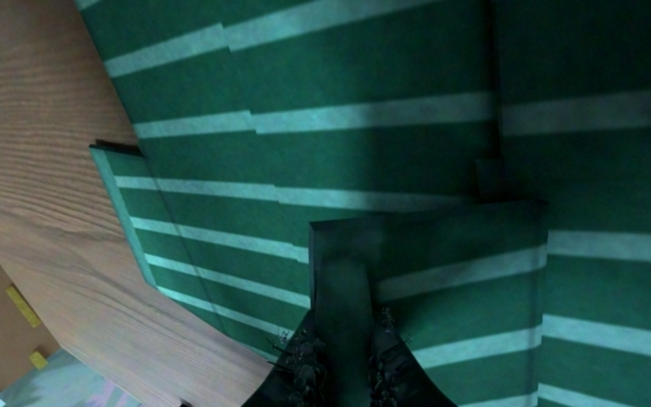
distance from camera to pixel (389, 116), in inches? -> Pixel (389, 116) sits about 3.7 in away.
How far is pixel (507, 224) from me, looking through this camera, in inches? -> About 3.2 in from the camera.
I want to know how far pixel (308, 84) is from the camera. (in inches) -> About 4.0 in from the camera.
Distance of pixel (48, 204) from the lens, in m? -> Its depth is about 0.286 m.
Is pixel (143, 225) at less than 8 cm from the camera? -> No
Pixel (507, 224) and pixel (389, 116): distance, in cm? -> It's about 3.8 cm.
